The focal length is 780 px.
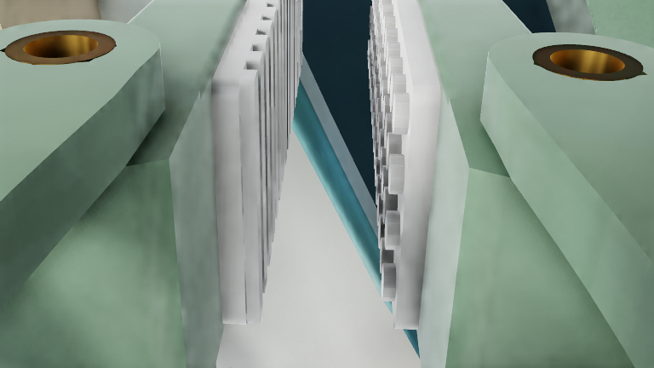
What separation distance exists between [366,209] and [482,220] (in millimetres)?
295

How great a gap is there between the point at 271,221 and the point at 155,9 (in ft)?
0.074

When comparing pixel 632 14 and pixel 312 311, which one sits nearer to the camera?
pixel 312 311

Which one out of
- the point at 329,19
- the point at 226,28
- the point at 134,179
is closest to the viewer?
the point at 134,179

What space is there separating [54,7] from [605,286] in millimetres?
244

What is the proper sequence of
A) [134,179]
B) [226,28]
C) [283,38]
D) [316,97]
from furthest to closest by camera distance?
1. [316,97]
2. [283,38]
3. [226,28]
4. [134,179]

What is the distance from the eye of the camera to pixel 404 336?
0.359 metres

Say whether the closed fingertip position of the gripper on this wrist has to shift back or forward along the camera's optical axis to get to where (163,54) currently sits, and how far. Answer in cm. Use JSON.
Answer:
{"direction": "back", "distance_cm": 6.0}

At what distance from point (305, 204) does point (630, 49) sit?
0.283m

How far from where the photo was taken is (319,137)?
12.32 inches

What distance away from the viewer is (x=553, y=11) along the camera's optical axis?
0.930 meters

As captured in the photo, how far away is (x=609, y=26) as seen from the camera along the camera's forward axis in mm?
710

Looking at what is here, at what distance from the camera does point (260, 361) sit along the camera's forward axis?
368mm

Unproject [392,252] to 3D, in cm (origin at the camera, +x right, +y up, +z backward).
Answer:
(0.6, -0.6, -6.8)

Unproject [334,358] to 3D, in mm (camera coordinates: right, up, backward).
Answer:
(3, -81, -366)

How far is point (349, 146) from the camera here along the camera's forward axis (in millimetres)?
1134

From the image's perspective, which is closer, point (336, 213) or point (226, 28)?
point (226, 28)

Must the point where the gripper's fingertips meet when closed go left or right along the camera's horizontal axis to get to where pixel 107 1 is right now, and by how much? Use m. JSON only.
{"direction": "left", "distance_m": 0.082}

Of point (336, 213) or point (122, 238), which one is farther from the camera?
point (336, 213)

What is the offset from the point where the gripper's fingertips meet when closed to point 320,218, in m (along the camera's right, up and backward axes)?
(-0.004, -0.042, -0.213)

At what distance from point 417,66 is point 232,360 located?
1.073ft

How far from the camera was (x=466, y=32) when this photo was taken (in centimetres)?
6.4

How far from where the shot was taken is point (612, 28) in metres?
0.710

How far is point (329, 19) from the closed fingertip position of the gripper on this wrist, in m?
0.948

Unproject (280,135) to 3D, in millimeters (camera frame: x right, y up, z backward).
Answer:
(-5, 5, -82)

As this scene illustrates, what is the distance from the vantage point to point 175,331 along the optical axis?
0.156ft

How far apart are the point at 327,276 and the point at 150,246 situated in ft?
0.993
